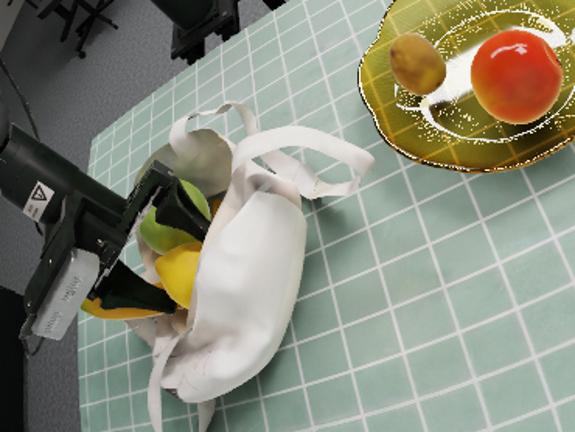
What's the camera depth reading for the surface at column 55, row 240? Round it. 12 inches.
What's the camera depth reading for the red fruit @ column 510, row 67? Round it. 12 inches.
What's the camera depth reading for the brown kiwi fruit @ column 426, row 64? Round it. 15 inches.
